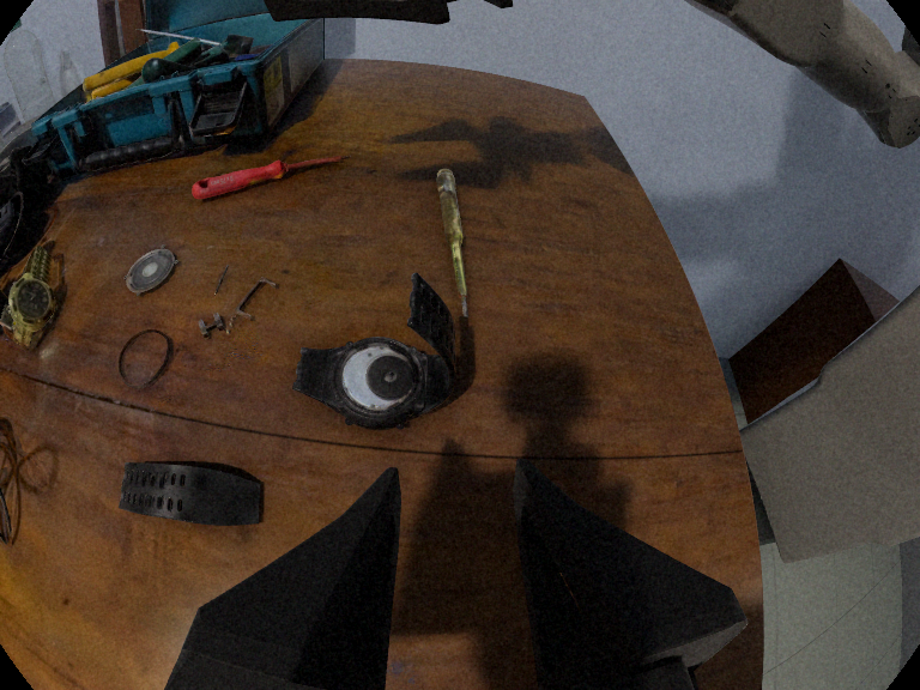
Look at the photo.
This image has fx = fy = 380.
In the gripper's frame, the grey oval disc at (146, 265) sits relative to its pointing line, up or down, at 5.4 centimetres up.
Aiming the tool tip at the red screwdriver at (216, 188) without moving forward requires 18.9 centimetres left and 10.1 centimetres up.
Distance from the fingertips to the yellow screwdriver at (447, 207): 20.5 centimetres.
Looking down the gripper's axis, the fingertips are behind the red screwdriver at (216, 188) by 18.8 centimetres.
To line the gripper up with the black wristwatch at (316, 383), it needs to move 6.7 centimetres left.
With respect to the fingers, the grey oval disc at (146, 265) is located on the left.
